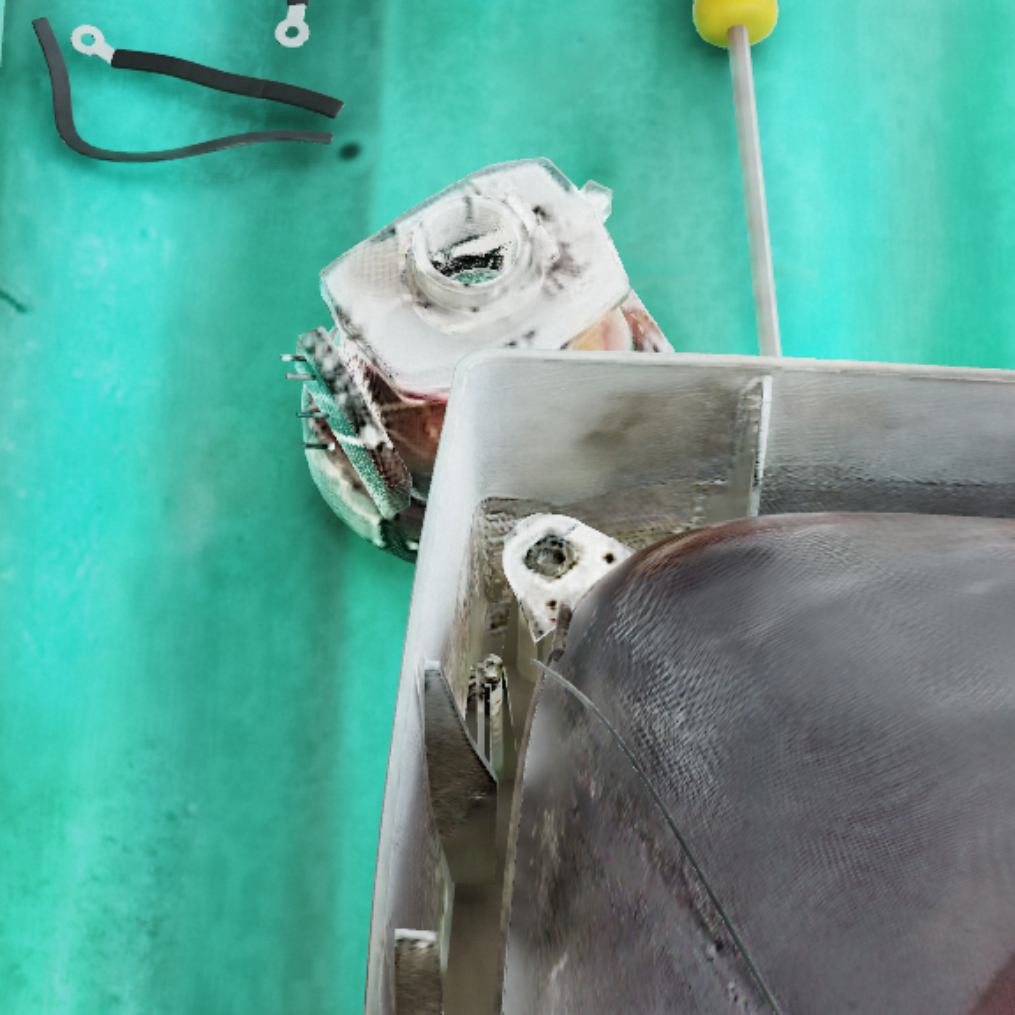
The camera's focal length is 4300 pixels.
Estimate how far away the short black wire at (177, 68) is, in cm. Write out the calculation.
Actual span ~ 7.9 cm
Opposite edges: (70, 37), (338, 115)
Span in pixels = sqrt((338 - 70)**2 + (115 - 37)**2) = 279 px
Distance = focal length * actual span / span in pixels = 4300 * 7.9 / 279 = 121.8 cm
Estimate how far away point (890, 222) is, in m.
1.146
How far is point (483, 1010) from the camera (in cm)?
100.6
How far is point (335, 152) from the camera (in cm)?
117.5
